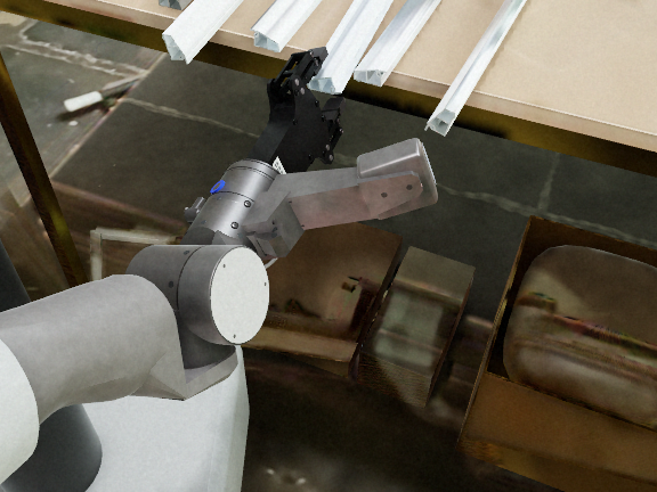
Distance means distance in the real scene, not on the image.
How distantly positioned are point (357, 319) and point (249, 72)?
63.4 cm

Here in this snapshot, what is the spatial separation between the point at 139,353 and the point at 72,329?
46 mm

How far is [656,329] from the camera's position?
106.6 cm

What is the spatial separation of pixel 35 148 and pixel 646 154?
842 millimetres

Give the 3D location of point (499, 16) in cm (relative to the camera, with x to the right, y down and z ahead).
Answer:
(16.5, -22.4, 70.4)

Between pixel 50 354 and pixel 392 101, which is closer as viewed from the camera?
pixel 50 354

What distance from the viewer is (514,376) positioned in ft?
3.523

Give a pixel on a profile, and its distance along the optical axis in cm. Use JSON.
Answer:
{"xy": [280, 29], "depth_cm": 69.9}

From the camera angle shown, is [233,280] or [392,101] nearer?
[233,280]

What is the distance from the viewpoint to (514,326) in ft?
3.575

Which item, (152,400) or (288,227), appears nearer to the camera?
(288,227)

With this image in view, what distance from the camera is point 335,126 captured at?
65.5cm

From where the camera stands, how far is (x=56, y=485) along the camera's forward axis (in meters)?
0.842

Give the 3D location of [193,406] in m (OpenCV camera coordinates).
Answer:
(-0.187, 0.221, 0.980)

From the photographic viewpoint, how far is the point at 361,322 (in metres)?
1.293

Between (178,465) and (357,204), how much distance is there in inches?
22.33

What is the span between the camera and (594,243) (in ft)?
3.967

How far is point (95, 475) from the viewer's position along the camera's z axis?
2.977ft
